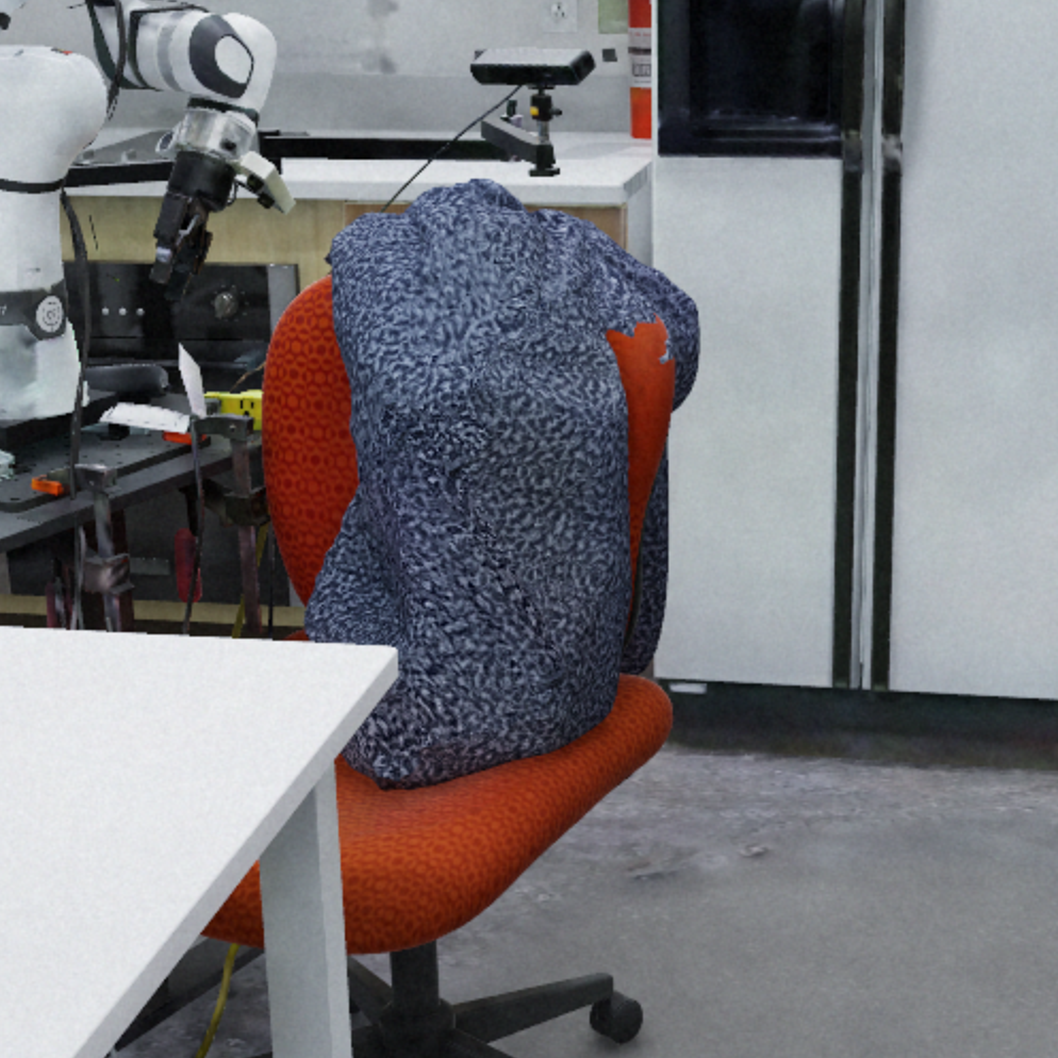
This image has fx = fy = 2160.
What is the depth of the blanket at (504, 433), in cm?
225.4
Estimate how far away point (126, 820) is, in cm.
139.8
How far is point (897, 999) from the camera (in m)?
2.719
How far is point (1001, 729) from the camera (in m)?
3.362
